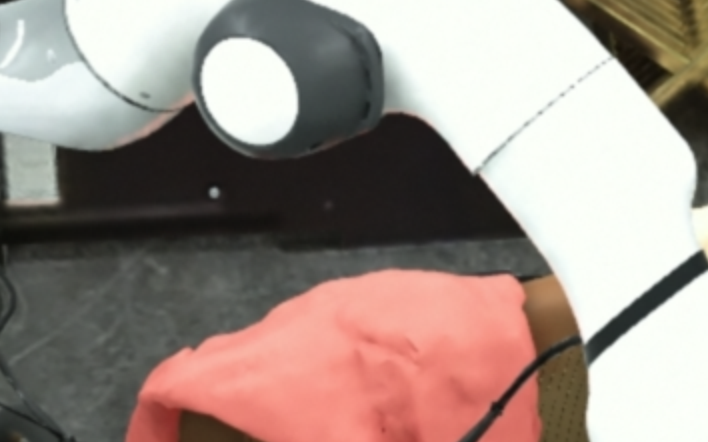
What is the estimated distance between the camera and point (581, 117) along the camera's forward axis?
9.175ft

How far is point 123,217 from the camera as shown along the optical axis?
4.98 meters

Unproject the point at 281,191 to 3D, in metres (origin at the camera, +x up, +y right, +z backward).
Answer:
(0.032, -0.077, -4.965)

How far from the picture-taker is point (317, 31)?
2812 mm

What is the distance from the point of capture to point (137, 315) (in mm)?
4936

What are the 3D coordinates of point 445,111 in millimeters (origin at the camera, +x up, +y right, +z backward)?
(66, 54, -2824)

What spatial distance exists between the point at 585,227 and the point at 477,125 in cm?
8.9

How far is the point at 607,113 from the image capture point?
2.80 metres

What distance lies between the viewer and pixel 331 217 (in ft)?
16.36

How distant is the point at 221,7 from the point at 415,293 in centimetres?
36.1

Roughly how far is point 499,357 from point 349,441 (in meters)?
0.12

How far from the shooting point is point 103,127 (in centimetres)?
297.3

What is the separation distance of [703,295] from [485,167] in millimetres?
157

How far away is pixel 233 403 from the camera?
3204 mm
